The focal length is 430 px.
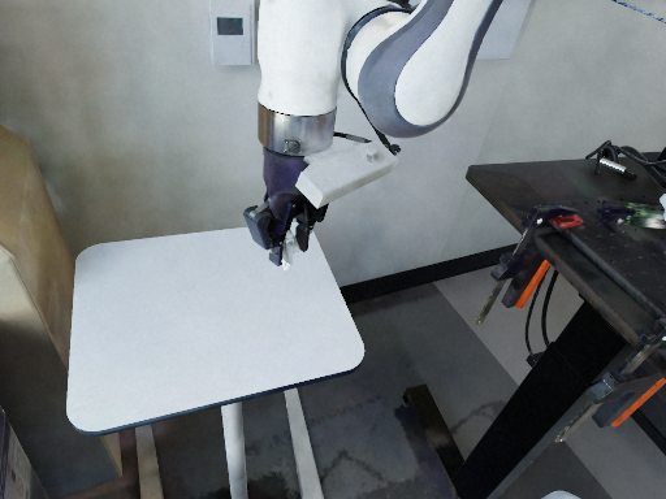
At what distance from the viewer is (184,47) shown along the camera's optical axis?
799 millimetres

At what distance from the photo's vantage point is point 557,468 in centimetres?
117.7

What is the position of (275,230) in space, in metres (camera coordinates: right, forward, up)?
(-0.076, 0.558, 0.025)

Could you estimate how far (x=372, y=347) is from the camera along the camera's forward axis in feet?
4.642

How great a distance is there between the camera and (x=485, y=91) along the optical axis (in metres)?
1.180

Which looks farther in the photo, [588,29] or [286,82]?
[588,29]

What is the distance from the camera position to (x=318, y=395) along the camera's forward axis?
1.259 m

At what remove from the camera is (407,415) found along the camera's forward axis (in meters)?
1.246

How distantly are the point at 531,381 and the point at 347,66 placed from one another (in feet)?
2.045

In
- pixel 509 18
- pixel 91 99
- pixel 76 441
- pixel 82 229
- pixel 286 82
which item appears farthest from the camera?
pixel 509 18

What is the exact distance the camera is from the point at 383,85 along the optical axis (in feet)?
1.210

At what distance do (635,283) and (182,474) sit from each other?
3.439ft

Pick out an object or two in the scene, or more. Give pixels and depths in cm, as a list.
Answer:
- black robot table (613,320): 51.1 cm
- small white side table (208,328): 63.9 cm

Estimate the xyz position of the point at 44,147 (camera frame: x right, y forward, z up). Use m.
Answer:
(-0.547, 0.809, 0.194)

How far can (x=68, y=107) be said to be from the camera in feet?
2.568

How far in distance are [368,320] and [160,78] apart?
100.6 centimetres

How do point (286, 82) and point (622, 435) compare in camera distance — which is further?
point (622, 435)

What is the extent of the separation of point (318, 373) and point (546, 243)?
14.55 inches
